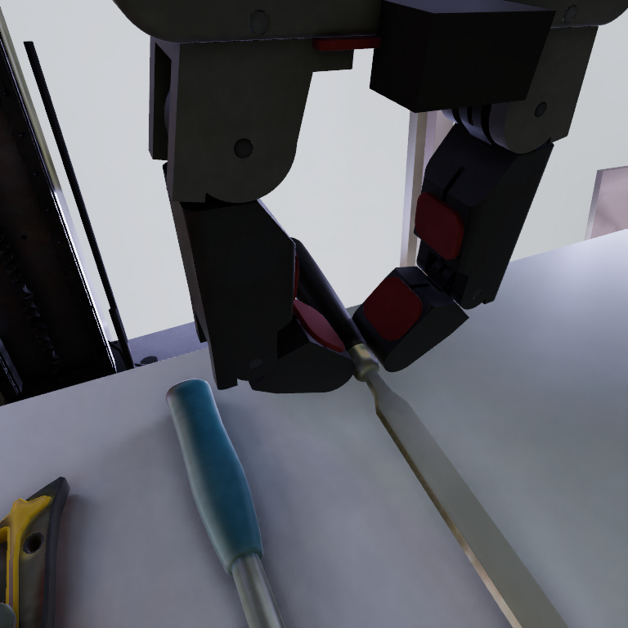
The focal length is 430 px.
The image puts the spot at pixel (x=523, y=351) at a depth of 32.9 cm.
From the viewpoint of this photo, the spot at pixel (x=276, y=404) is 29.0 cm away.
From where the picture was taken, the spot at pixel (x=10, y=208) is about 51.2 cm away.
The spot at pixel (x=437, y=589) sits 18.6 cm from the camera.
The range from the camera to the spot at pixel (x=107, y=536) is 21.3 cm.
